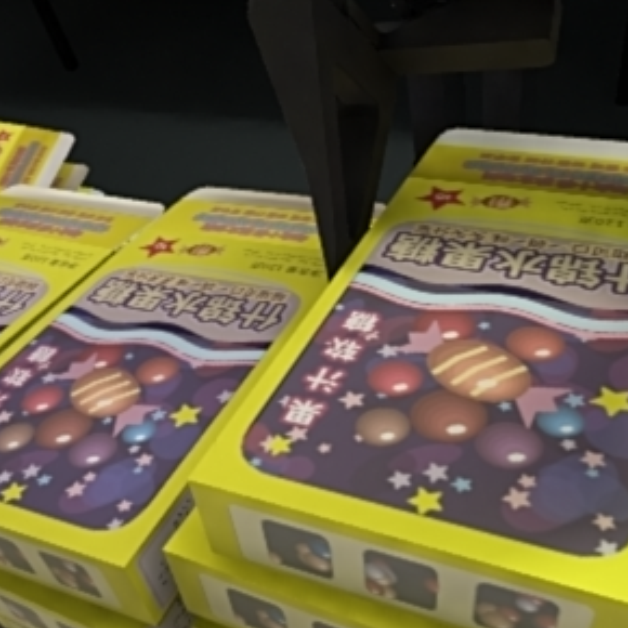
How much distance lies between the candy box @ (566,351) and the spot at (468,568), point to point, in mm?
68 millimetres
How much distance lies between the spot at (53,241) and the spot at (592,332), point to point, in mm?
235 millimetres
How much distance lies between the spot at (356,332) and the spot at (319,9), point to point, in mm?
83 millimetres
